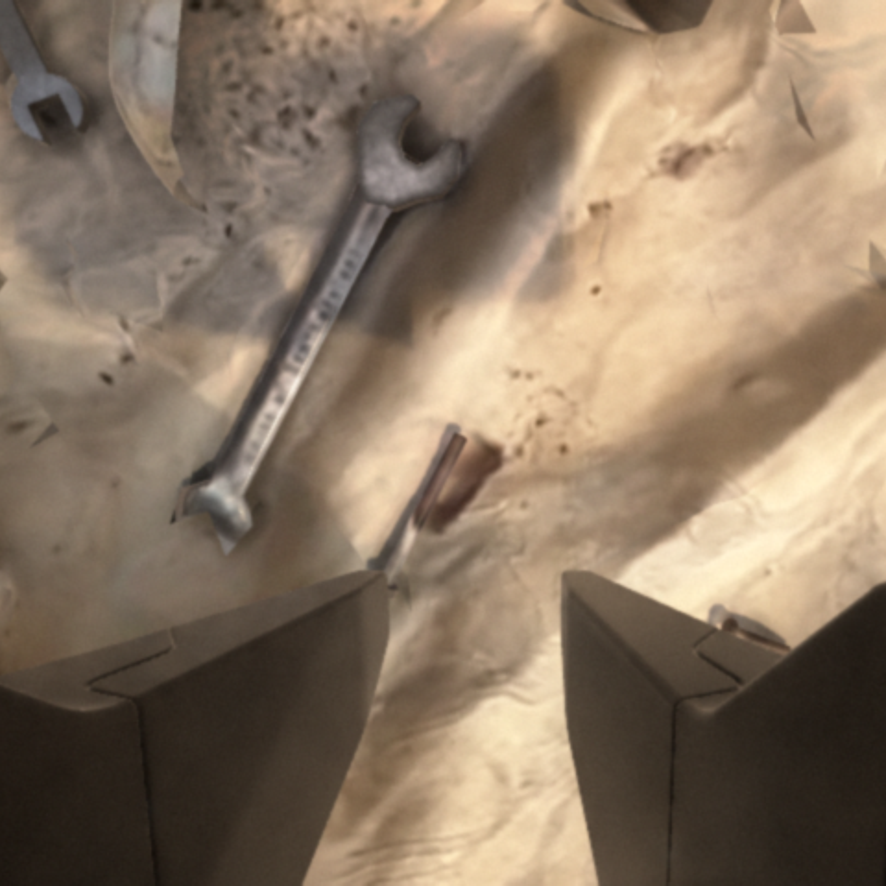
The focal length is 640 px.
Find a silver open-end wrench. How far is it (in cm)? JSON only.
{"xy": [351, 240], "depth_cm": 16.3}
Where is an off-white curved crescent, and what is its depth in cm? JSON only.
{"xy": [139, 87], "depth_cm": 14.1}
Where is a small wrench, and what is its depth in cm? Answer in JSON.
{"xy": [34, 87], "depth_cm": 15.7}
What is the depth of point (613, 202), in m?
0.169
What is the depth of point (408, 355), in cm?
17.1
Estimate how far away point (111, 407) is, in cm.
17.2
